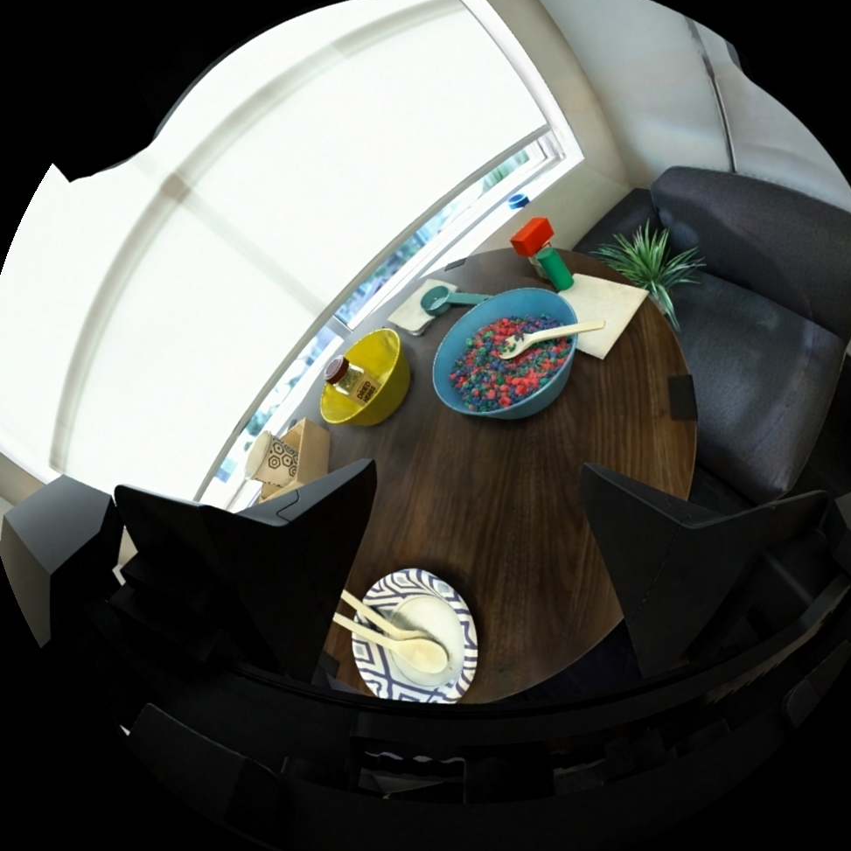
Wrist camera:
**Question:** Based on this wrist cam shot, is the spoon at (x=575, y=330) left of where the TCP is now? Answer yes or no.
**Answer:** no

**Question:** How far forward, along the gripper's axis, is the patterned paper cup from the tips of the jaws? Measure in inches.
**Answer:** 12.1

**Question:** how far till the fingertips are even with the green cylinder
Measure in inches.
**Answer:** 13.3

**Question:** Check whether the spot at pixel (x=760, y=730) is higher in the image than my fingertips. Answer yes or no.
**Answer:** no

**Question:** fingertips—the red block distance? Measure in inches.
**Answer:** 15.5

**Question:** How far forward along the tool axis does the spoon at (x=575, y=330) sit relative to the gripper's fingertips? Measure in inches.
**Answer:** 7.9

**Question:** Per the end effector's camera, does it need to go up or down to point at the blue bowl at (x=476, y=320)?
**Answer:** up

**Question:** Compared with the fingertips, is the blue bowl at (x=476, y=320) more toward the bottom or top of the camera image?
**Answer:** top

